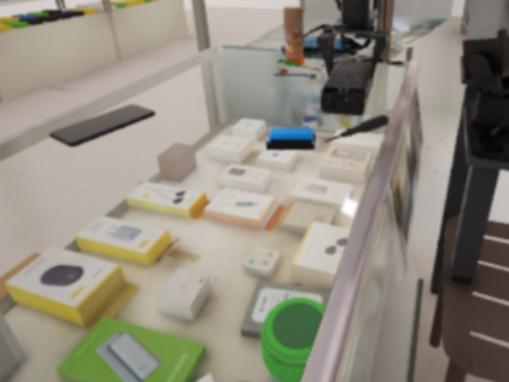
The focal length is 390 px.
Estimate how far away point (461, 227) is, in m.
0.703
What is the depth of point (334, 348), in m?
0.314
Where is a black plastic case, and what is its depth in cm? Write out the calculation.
Position in the image: (350, 71)
Edge pixels: (329, 76), (370, 79)
Apparent size = √((370 − 329)² + (79 − 76)²) = 41 px
Real size ≈ 8.2 cm
Depth = focal length × real size ÷ apparent size = 390 × 8.2 ÷ 41 = 78.0 cm
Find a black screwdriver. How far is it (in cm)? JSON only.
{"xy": [374, 124], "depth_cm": 66.4}
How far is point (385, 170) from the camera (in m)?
0.557
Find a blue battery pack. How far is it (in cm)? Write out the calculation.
Position in the image: (301, 134)
Edge pixels: (269, 138), (315, 138)
Apparent size = 315 − 269 = 46 px
Real size ≈ 7.1 cm
Depth = focal length × real size ÷ apparent size = 390 × 7.1 ÷ 46 = 60.2 cm
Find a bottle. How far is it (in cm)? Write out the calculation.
Position in the image: (295, 52)
Edge pixels: (293, 5), (293, 59)
Apparent size = 59 − 5 = 54 px
Real size ≈ 13.5 cm
Depth = focal length × real size ÷ apparent size = 390 × 13.5 ÷ 54 = 97.5 cm
